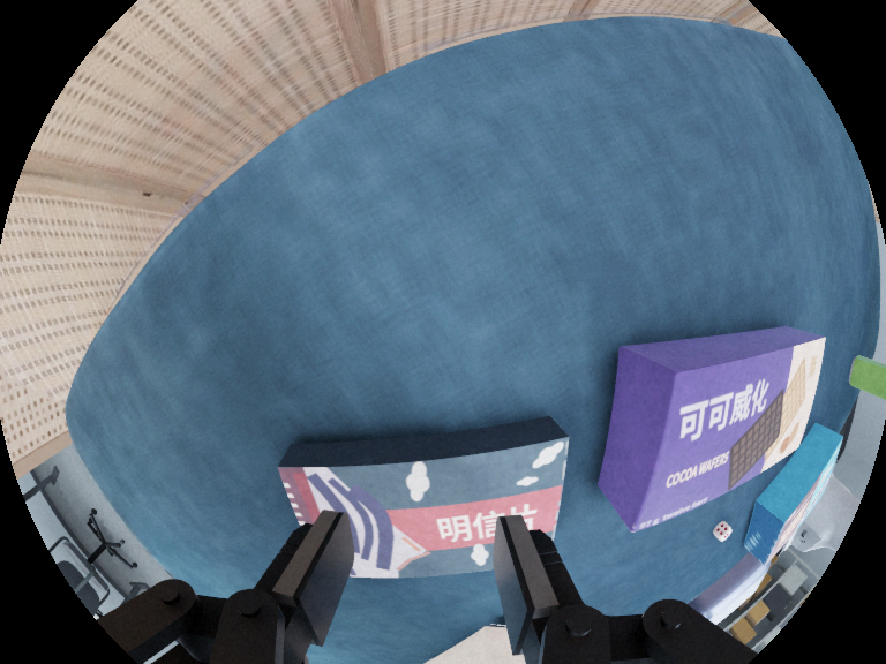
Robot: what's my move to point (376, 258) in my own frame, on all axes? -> 2.4 cm to the left / 9.2 cm up / 6.8 cm forward
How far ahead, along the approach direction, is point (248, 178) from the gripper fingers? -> 5.9 cm
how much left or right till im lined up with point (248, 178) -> 9.4 cm to the left
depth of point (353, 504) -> 13.6 cm
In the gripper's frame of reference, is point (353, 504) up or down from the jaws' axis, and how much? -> 2.8 cm down
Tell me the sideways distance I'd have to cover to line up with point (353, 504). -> 3.9 cm to the left
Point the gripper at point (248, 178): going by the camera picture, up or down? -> Up
